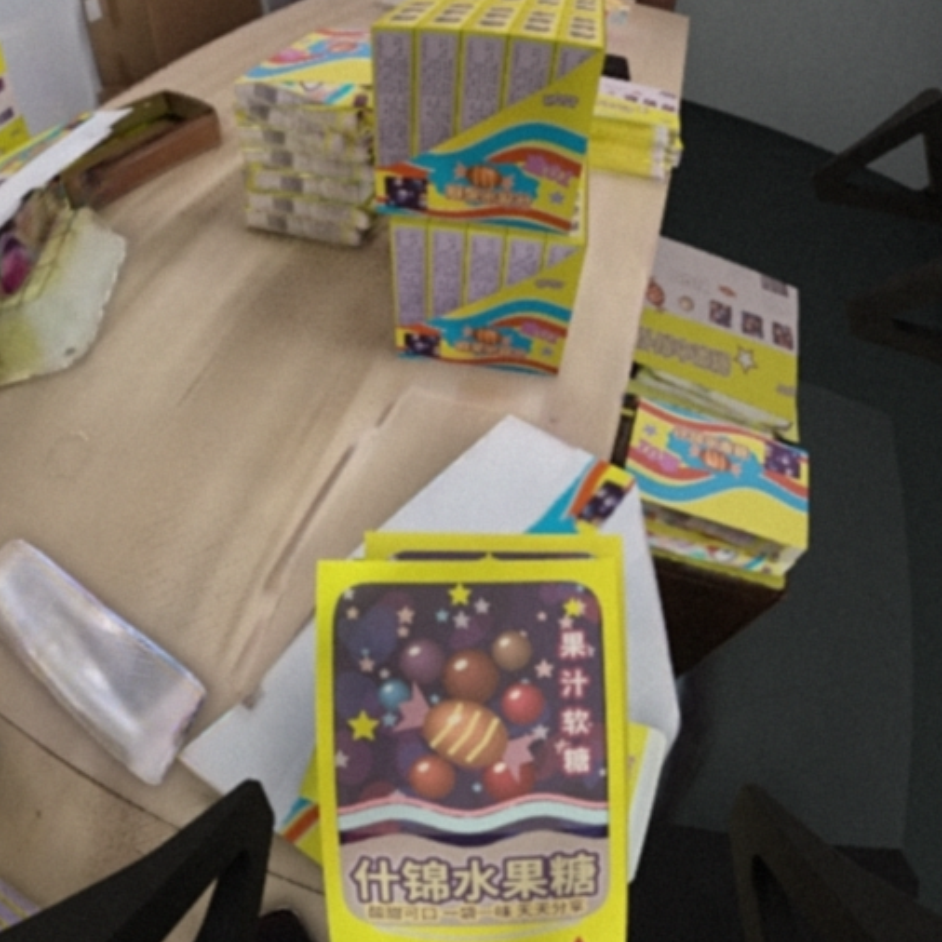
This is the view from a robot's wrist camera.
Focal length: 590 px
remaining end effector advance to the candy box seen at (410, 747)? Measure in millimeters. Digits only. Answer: 52
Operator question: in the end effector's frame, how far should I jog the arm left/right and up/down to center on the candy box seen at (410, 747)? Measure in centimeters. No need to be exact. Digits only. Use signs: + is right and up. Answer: (-3, -4)
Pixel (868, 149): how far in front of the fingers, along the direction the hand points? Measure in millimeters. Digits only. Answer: 166
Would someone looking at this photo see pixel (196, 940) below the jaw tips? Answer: yes
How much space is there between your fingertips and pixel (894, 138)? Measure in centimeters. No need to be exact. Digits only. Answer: 29
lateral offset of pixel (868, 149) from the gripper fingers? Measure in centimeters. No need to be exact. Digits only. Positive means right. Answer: 16
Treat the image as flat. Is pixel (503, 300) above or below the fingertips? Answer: above
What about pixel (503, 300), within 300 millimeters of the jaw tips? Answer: no
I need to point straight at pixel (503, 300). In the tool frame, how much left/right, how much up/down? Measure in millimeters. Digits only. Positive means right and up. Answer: (-7, 63)
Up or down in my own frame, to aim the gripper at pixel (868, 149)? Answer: up
